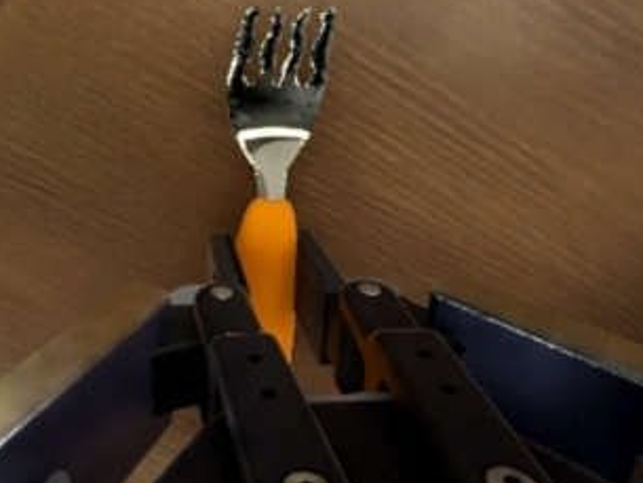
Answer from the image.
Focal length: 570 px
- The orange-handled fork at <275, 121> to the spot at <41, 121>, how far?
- ~7.1 cm.
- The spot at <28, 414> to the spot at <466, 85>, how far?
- ~15.7 cm.
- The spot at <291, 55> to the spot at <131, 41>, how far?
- ~4.8 cm.
